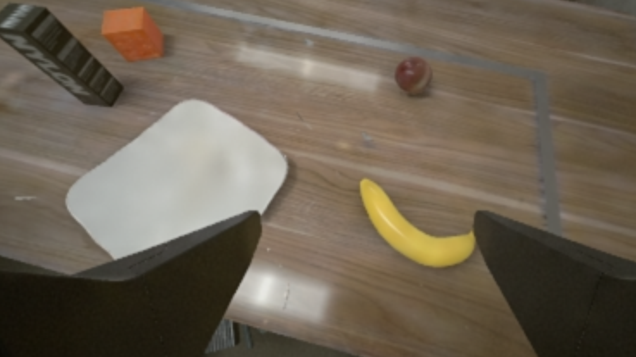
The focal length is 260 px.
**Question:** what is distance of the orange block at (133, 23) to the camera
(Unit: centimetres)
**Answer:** 45.1

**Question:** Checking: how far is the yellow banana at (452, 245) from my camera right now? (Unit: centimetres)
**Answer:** 28.6

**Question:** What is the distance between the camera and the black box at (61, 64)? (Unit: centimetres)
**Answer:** 38.1

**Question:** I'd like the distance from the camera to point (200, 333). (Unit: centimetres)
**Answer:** 8.1

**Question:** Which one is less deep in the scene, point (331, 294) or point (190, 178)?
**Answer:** point (331, 294)

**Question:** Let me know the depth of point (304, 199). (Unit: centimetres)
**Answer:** 36.3

